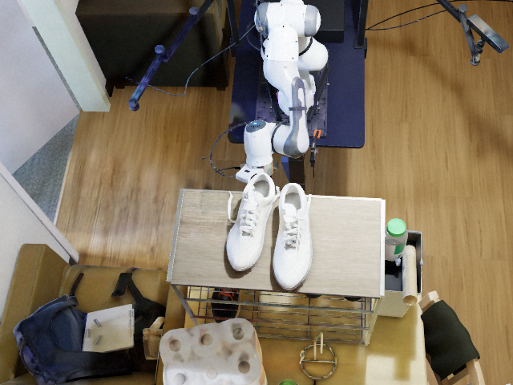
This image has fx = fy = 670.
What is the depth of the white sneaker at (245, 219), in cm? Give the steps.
Real size ~ 28.5 cm
Opposite edges: (231, 265), (260, 172)
Apparent size = sqrt((260 - 231)**2 + (265 - 172)**2) = 97 px
Depth = focal length * real size / apparent size = 670 * 28.5 / 97 = 196.9 cm
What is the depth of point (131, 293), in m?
2.909
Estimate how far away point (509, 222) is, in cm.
342.6
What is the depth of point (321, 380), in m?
2.415
